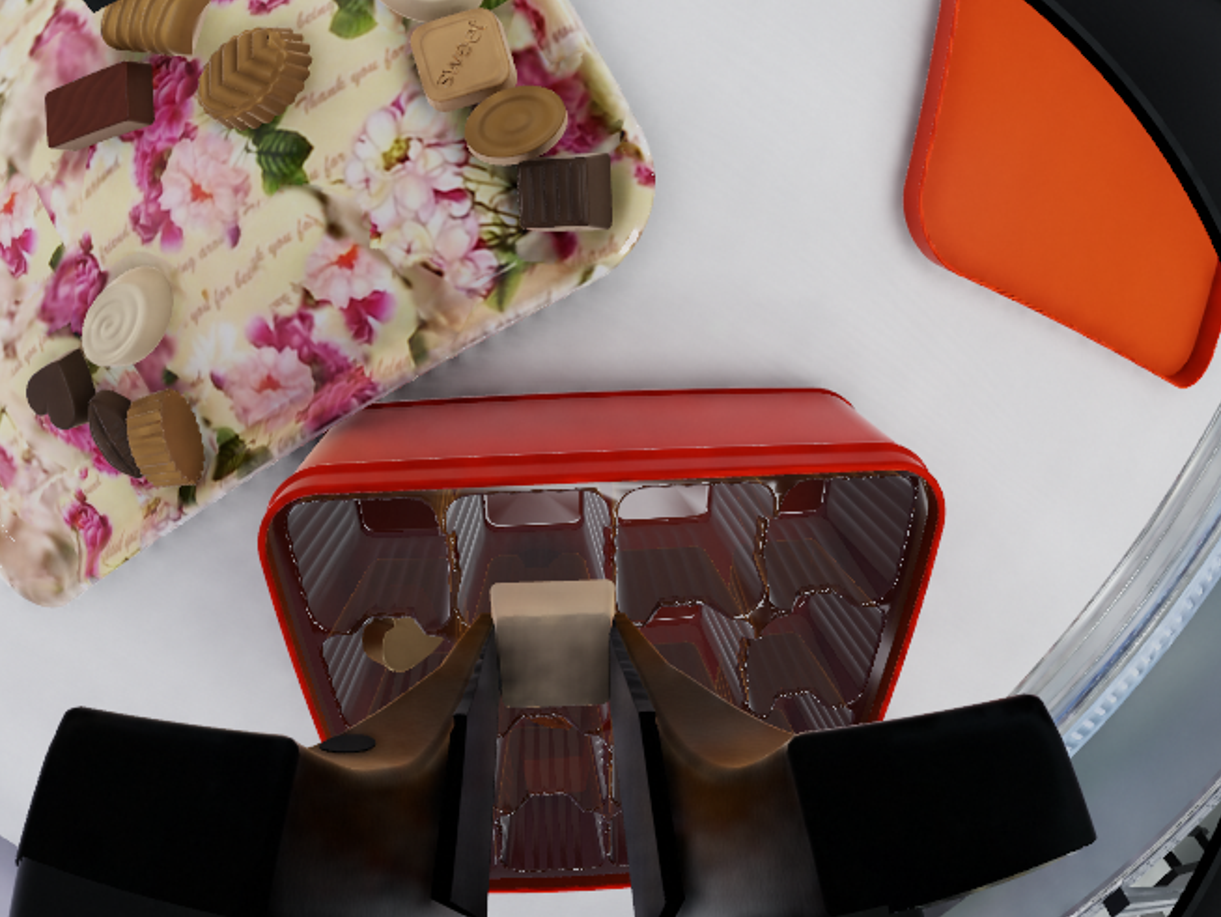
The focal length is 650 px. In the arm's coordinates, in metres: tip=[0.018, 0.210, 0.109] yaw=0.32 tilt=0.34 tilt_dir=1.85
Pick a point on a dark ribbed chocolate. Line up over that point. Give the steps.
Dark ribbed chocolate: pixel (583, 185)
Going straight down, the gripper lands at: (549, 481)
Gap right in the picture ~ 0.011 m
Gap up in the picture ~ 0.091 m
Picture right, in the arm's axes = (cos(yaw), sin(yaw)) = (cos(0.32), sin(0.32)) = (0.949, 0.315)
Picture up, in the arm's axes = (-sin(yaw), cos(yaw)) = (-0.315, 0.949)
Move = gap right * picture right + gap up * picture up = 0.011 * (0.949, 0.315) + 0.091 * (-0.315, 0.949) = (-0.018, 0.090) m
New position = tip + move = (0.018, 0.210) + (-0.018, 0.090) = (0.000, 0.300) m
Length of the move = sqrt((-0.018)**2 + 0.090**2) = 0.092 m
Lined up to begin with (within 0.02 m)? 0.092 >= 0.02, so no
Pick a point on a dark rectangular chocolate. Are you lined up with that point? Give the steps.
Dark rectangular chocolate: pixel (99, 107)
Going straight down, the gripper lands at: (549, 481)
Gap right in the picture ~ -0.131 m
Gap up in the picture ~ 0.134 m
Picture right, in the arm's axes = (cos(yaw), sin(yaw)) = (cos(0.32), sin(0.32)) = (0.949, 0.315)
Picture up, in the arm's axes = (-sin(yaw), cos(yaw)) = (-0.315, 0.949)
Move = gap right * picture right + gap up * picture up = -0.131 * (0.949, 0.315) + 0.134 * (-0.315, 0.949) = (-0.167, 0.086) m
New position = tip + move = (0.018, 0.210) + (-0.167, 0.086) = (-0.149, 0.296) m
Length of the move = sqrt((-0.167)**2 + 0.086**2) = 0.188 m
Lined up (within 0.02 m)? 0.188 >= 0.02, so no
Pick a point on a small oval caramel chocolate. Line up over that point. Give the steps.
Small oval caramel chocolate: pixel (491, 126)
Going straight down, the gripper lands at: (549, 481)
Gap right in the picture ~ -0.012 m
Gap up in the picture ~ 0.108 m
Picture right, in the arm's axes = (cos(yaw), sin(yaw)) = (cos(0.32), sin(0.32)) = (0.949, 0.315)
Picture up, in the arm's axes = (-sin(yaw), cos(yaw)) = (-0.315, 0.949)
Move = gap right * picture right + gap up * picture up = -0.012 * (0.949, 0.315) + 0.108 * (-0.315, 0.949) = (-0.045, 0.099) m
New position = tip + move = (0.018, 0.210) + (-0.045, 0.099) = (-0.027, 0.309) m
Length of the move = sqrt((-0.045)**2 + 0.099**2) = 0.109 m
Lined up to begin with (within 0.02 m)? 0.109 >= 0.02, so no
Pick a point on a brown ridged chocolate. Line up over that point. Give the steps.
Brown ridged chocolate: pixel (247, 99)
Going straight down, the gripper lands at: (549, 481)
Gap right in the picture ~ -0.078 m
Gap up in the picture ~ 0.124 m
Picture right, in the arm's axes = (cos(yaw), sin(yaw)) = (cos(0.32), sin(0.32)) = (0.949, 0.315)
Picture up, in the arm's axes = (-sin(yaw), cos(yaw)) = (-0.315, 0.949)
Move = gap right * picture right + gap up * picture up = -0.078 * (0.949, 0.315) + 0.124 * (-0.315, 0.949) = (-0.113, 0.093) m
New position = tip + move = (0.018, 0.210) + (-0.113, 0.093) = (-0.095, 0.303) m
Length of the move = sqrt((-0.113)**2 + 0.093**2) = 0.146 m
Lined up to begin with (within 0.02 m)? 0.146 >= 0.02, so no
